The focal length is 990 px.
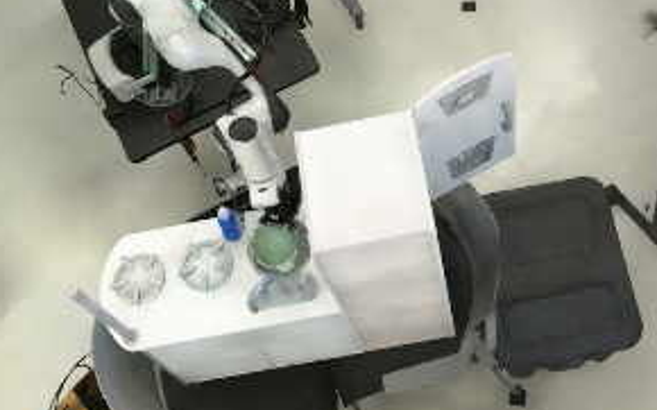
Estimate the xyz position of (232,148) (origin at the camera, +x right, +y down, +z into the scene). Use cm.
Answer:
(-21.2, -12.5, 217.7)

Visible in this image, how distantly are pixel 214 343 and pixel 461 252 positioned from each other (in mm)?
765

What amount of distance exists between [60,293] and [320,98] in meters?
1.16

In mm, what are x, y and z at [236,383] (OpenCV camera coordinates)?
(-257, 502, 2780)

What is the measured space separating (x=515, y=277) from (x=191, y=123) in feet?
3.42

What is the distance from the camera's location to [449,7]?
11.997 ft

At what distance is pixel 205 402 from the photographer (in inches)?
109.16

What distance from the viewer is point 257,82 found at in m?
2.25

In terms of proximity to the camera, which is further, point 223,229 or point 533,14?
point 533,14

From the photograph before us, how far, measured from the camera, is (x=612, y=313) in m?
2.80

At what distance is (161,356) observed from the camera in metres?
2.47

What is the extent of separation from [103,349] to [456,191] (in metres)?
0.99

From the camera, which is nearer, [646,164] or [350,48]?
[646,164]

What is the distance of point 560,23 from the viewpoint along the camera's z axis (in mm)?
3543

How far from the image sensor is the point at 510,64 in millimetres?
2102

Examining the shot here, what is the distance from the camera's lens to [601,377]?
3.02m

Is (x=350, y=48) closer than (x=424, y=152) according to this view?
No
